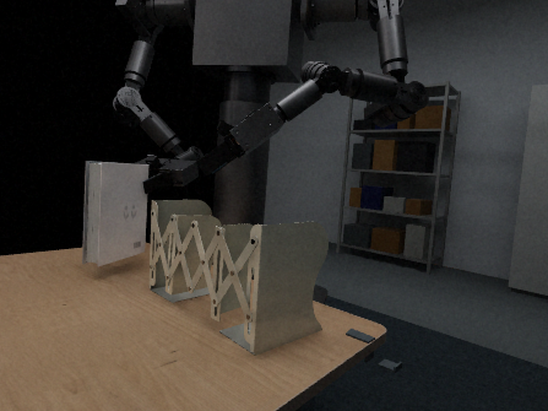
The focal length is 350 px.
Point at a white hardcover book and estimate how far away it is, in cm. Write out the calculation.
Location: (120, 222)
Edges: (113, 262), (116, 163)
Apparent size = √((116 − 113)² + (262 − 163)²) = 99 px
Real size ≈ 20.9 cm
Distance = focal length × real size / apparent size = 350 × 20.9 / 99 = 73.9 cm
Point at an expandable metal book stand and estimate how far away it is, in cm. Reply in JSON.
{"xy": [234, 257], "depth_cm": 54.2}
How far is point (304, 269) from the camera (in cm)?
51.4
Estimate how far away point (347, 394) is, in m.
1.36
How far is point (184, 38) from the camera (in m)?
2.15
